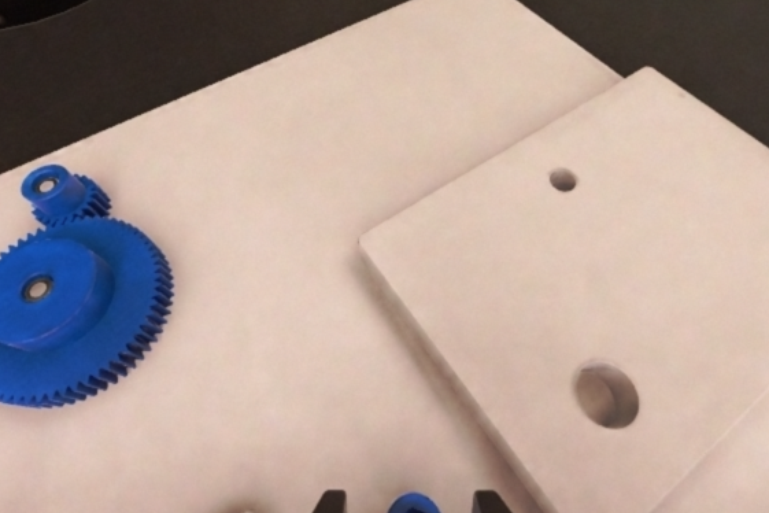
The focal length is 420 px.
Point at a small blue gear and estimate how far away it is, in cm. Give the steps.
Pixel: (89, 194)
Edge pixels: (59, 164), (70, 220)
Apparent size = √((70 − 59)² + (220 − 164)²) = 57 px
Physical size ≈ 2.0 cm
Depth = focal length × physical size ÷ apparent size = 420 × 2.0 ÷ 57 = 14.7 cm
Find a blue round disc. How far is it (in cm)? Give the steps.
Pixel: (111, 303)
Edge pixels: (8, 252), (117, 381)
Apparent size = √((117 − 8)² + (381 − 252)²) = 169 px
Physical size ≈ 5.2 cm
Depth = focal length × physical size ÷ apparent size = 420 × 5.2 ÷ 169 = 12.9 cm
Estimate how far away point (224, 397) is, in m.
0.129
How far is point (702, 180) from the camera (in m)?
0.152
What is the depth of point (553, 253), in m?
0.138
